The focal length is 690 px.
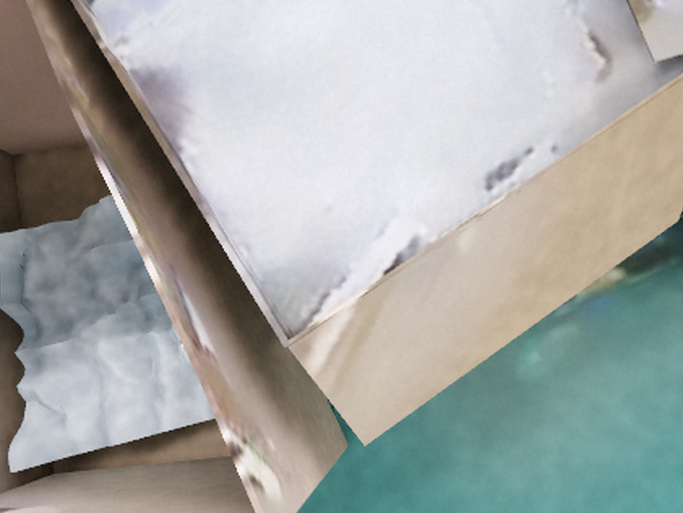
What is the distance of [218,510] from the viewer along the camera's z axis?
23.82 inches

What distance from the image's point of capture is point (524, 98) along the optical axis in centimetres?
53.2

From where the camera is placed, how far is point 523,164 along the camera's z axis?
20.53 inches

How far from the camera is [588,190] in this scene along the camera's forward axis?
0.531m

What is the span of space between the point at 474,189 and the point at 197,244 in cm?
28.3

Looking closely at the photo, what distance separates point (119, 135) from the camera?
60.9 centimetres

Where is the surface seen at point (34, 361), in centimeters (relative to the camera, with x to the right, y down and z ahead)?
(-39.1, 13.5, 92.9)

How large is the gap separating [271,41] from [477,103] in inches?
6.64

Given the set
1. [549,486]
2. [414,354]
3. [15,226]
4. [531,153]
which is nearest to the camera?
[531,153]

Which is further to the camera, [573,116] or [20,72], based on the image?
[20,72]

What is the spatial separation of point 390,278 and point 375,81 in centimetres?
16.0

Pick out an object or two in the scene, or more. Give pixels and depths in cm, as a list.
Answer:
- brown carton (549, 234): 54.6 cm

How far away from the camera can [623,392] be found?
0.892m

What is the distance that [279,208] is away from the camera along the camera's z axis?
21.55 inches

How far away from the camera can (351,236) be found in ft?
1.751

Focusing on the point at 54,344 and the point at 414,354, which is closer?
the point at 414,354

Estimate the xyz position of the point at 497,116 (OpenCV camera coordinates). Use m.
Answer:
(0.122, -0.109, 0.535)

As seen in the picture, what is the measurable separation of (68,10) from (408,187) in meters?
0.344
